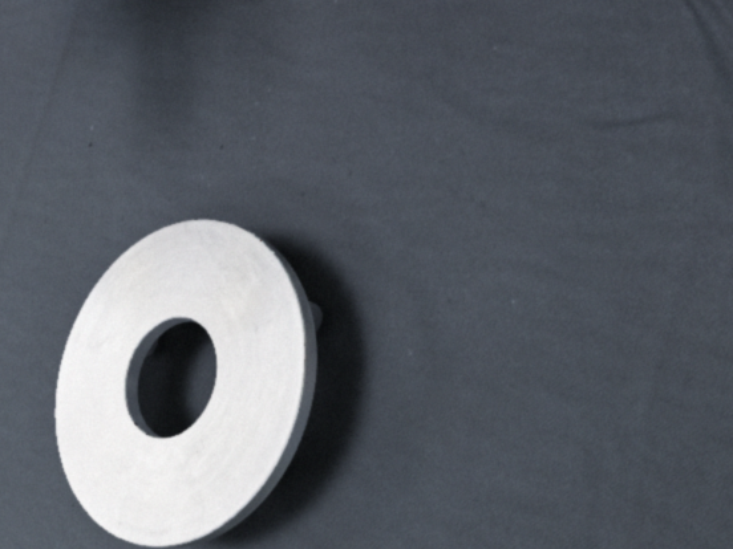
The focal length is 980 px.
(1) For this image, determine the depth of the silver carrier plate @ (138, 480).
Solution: Around 15.5 inches.
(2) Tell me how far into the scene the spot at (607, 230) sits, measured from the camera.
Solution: Around 13.9 inches.
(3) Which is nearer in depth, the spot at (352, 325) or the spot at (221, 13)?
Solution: The spot at (352, 325).
